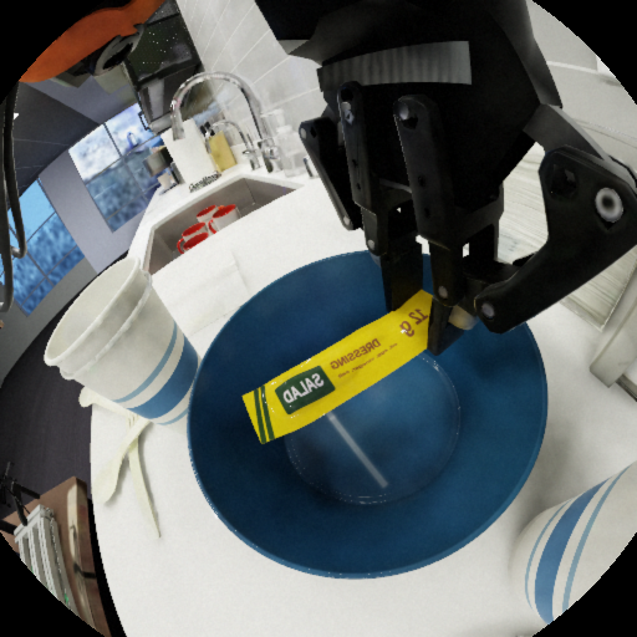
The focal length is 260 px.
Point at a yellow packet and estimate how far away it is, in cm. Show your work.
Location: (381, 351)
Opposite edges: (332, 344), (360, 391)
Span in pixels = √((360 - 332)² + (391 - 344)²) = 55 px
True span ≈ 2.6 cm
Depth = focal length · true span / span in pixels = 260 · 2.6 / 55 = 12.3 cm
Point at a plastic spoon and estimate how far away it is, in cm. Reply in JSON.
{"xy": [103, 475], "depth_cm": 16.7}
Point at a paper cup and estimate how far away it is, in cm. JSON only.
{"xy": [123, 289], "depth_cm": 10.7}
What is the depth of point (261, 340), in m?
0.172
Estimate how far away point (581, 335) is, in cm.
13.7
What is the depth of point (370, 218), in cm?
9.8
